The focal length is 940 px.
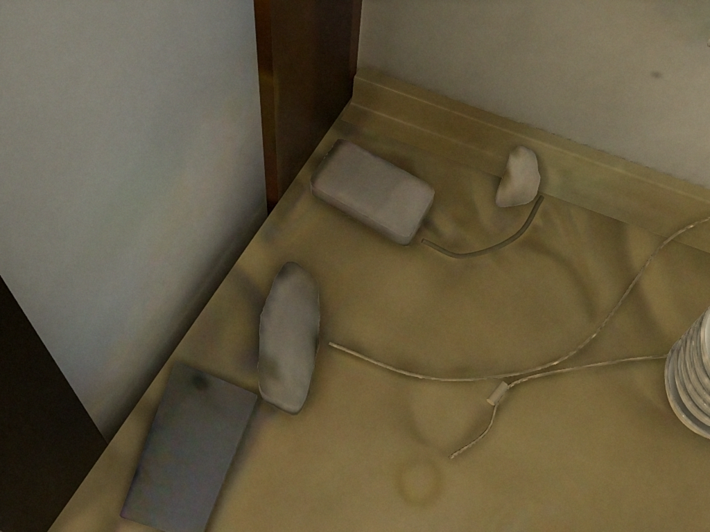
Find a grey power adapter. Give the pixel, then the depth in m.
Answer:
(366, 193), 0.994 m

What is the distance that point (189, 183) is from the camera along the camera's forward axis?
2.652 feet

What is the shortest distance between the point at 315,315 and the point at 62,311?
0.953 ft

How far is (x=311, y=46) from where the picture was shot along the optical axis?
878 millimetres

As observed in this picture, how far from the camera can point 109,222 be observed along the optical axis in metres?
0.704

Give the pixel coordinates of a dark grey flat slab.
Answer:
[179,456]

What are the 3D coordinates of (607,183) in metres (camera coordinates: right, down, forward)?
(0.273, -0.090, 1.021)

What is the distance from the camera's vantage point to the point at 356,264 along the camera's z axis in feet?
3.231

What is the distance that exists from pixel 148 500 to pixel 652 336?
52.3cm

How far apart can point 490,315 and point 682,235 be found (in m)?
0.237

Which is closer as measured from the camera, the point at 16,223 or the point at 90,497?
the point at 16,223

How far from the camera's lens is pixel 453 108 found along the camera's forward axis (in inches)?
40.21

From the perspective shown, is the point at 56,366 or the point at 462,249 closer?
the point at 56,366

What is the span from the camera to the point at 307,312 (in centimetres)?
92.8

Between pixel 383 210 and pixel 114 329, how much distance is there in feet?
1.032

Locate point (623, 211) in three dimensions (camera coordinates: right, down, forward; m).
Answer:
(0.293, -0.059, 1.029)

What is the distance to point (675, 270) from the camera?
3.285 ft

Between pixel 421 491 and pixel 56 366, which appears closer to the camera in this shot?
pixel 56 366

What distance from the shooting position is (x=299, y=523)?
0.861 m
